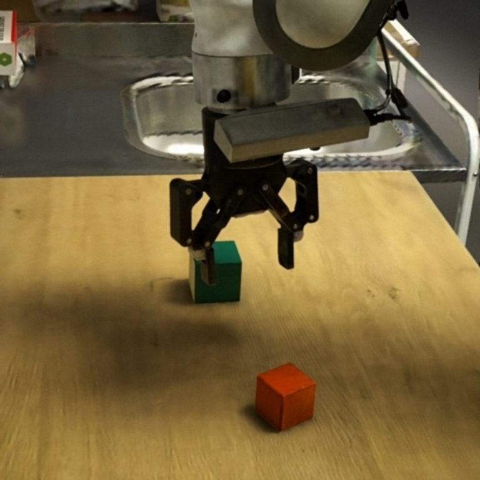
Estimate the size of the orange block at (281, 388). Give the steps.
Real size ~ 5.4 cm
Opposite edges: (273, 368), (297, 424)
Size in pixels = sqrt((297 - 273)**2 + (424 - 368)**2) = 61 px
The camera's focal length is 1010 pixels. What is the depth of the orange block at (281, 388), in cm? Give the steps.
Depth = focal length * real size / size in pixels = 1010 * 5.4 / 61 = 89.4 cm
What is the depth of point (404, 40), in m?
2.008
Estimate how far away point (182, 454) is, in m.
0.867
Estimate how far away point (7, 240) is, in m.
1.197
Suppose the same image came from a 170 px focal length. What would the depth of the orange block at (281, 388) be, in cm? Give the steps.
Depth = focal length * real size / size in pixels = 170 * 5.4 / 61 = 15.0 cm
